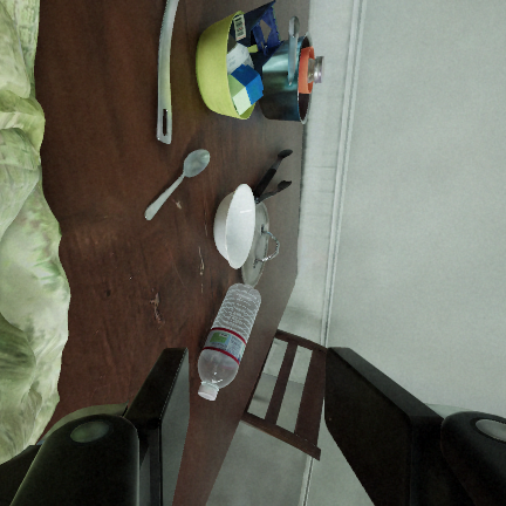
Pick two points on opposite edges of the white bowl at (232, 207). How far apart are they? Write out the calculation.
Actual size ≈ 12.1 cm
Edge pixels: (229, 263), (239, 185)
Size in pixels = √((239 − 229)² + (263 − 185)²) = 79 px
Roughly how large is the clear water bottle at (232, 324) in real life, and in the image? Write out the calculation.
Actual size ≈ 17.9 cm
Edge pixels: (209, 386), (248, 284)
Size in pixels = √((248 − 209)² + (386 − 284)²) = 109 px
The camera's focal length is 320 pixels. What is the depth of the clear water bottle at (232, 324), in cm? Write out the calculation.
Depth = focal length × actual size / size in pixels = 320 × 17.9 / 109 = 52.6 cm
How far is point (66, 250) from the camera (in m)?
0.249
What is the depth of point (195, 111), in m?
0.402
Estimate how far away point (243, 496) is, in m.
1.152
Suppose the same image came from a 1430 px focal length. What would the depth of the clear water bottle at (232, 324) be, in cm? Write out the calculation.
Depth = focal length × actual size / size in pixels = 1430 × 17.9 / 109 = 234.8 cm
